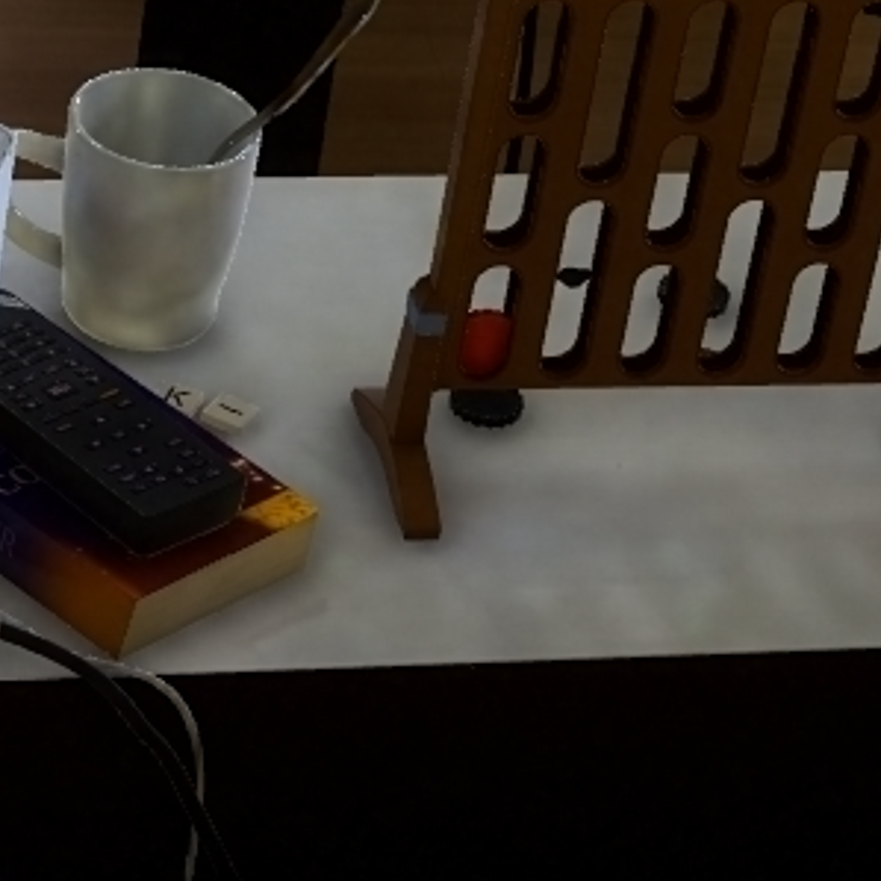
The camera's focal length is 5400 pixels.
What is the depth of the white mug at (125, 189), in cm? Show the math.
Actual span: about 11.8 cm
Opposite edges: (96, 338), (150, 68)
Span in pixels = sqrt((150 - 96)^2 + (338 - 68)^2) = 275 px
Depth = focal length * actual span / span in pixels = 5400 * 11.8 / 275 = 231.7 cm
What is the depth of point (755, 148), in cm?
372.8
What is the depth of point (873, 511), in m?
2.30
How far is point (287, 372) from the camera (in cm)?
232.0
